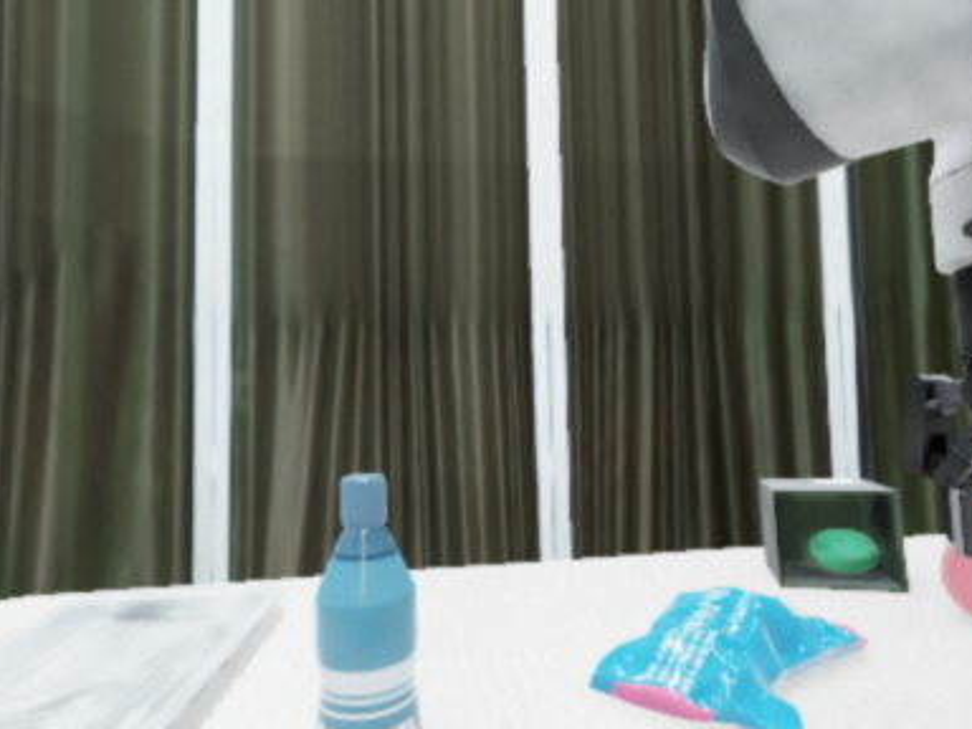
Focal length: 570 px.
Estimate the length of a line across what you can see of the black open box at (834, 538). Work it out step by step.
Actual span ≈ 10.7 cm
Edges: (834, 479), (834, 589)
Apparent span = 589 - 479 = 110 px
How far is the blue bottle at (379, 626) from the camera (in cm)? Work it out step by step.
Actual span ≈ 4.2 cm
Edges: (313, 629), (417, 625)
Apparent span = √((417 - 313)² + (629 - 625)²) = 104 px
Depth = focal length · actual span / apparent span = 570 · 4.2 / 104 = 23.0 cm
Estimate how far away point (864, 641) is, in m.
0.400
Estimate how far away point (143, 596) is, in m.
0.528
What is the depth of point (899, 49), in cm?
23.3
